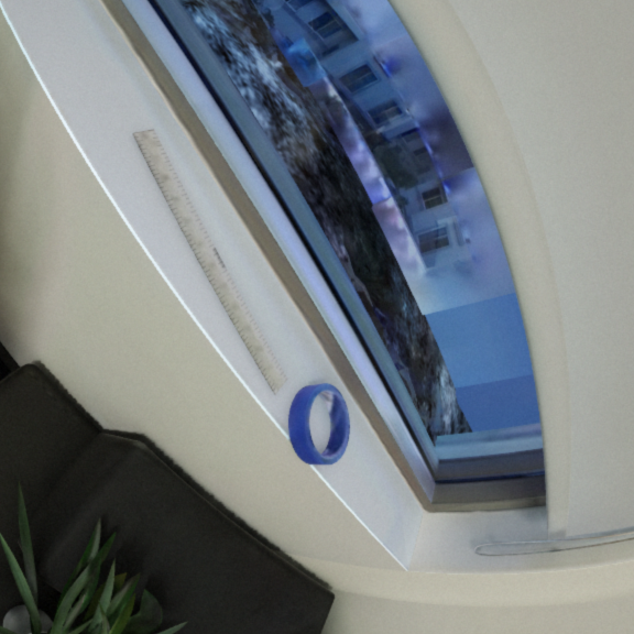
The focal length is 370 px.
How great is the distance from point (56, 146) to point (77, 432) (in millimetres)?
556

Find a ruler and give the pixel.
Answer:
[223,288]

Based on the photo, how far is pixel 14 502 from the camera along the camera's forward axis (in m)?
0.439

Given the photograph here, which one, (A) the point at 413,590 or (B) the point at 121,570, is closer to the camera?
(B) the point at 121,570

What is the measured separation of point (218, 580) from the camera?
1.807ft

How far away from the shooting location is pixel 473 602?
0.642 metres

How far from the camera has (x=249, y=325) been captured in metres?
0.385

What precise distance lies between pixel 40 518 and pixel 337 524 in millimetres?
500

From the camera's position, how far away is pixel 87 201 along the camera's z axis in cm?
28.8

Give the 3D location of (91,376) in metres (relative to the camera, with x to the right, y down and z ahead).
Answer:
(-0.363, 0.098, 0.520)

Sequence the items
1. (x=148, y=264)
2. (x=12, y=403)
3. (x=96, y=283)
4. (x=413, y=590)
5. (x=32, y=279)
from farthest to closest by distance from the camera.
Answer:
(x=413, y=590) → (x=12, y=403) → (x=32, y=279) → (x=96, y=283) → (x=148, y=264)

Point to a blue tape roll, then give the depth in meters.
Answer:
[303, 416], 0.396 meters

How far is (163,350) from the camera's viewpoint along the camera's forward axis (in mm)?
384

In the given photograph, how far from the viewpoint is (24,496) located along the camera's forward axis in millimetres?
459

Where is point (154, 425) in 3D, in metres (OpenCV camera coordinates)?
(-0.254, 0.172, 0.530)

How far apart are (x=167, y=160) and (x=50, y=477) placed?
59.6 cm

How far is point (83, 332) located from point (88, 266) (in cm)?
14.3

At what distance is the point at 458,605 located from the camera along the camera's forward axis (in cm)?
68.8

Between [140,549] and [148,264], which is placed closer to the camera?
[148,264]
